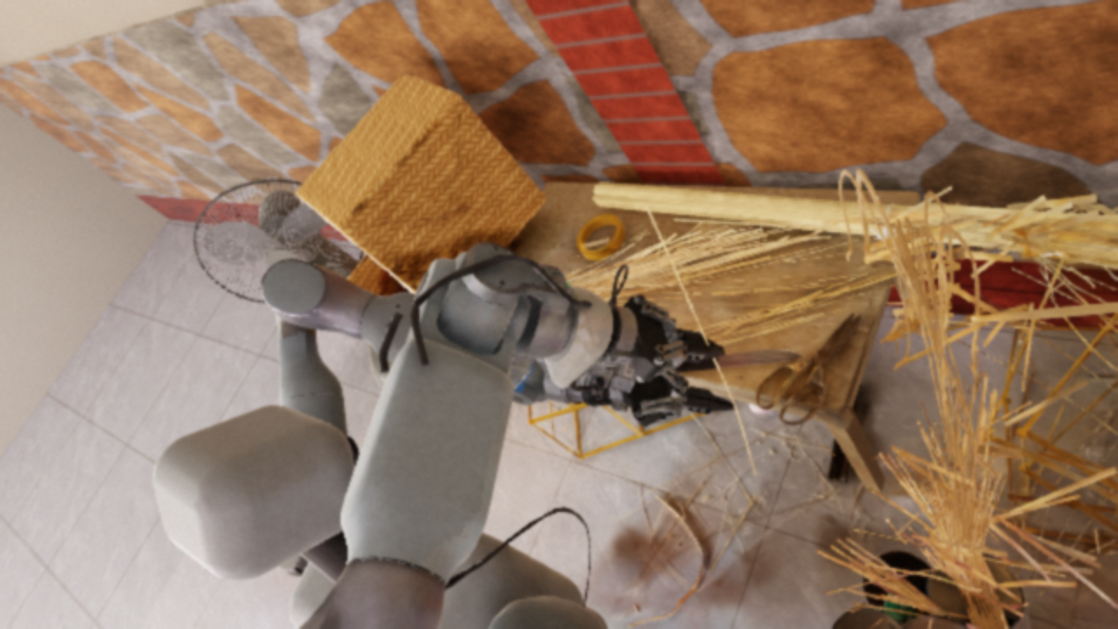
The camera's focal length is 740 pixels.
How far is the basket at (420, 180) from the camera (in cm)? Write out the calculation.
Real size ~ 32.8 cm
Edge pixels: (368, 254), (485, 125)
Apparent size = sqrt((485 - 368)**2 + (254 - 125)**2) = 174 px
Distance = focal length * real size / apparent size = 740 * 32.8 / 174 = 139.5 cm
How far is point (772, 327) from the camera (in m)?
1.200
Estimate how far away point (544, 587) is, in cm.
84.2
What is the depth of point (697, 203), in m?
1.386
